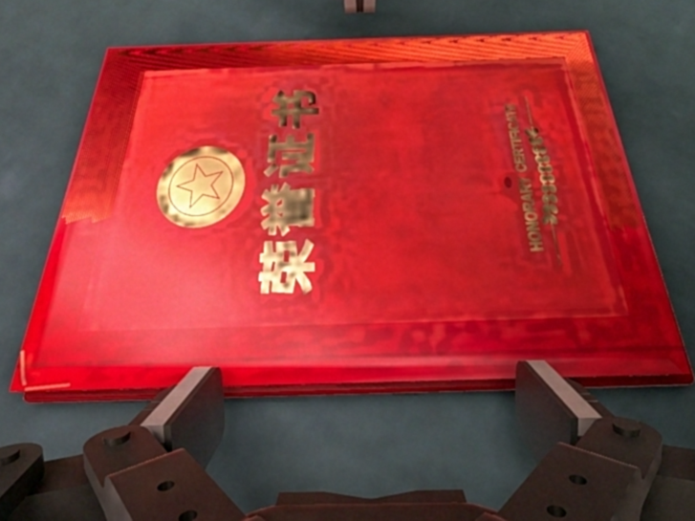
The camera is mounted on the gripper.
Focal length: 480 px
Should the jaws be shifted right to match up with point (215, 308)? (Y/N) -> N
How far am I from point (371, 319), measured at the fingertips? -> About 24 millimetres
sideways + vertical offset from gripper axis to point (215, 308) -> 52 millimetres to the left, 19 millimetres up
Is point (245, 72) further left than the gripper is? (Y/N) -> Y
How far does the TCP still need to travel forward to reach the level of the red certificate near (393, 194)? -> About 43 millimetres
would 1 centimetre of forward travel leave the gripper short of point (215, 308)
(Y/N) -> Y
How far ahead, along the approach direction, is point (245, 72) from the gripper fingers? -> About 76 millimetres
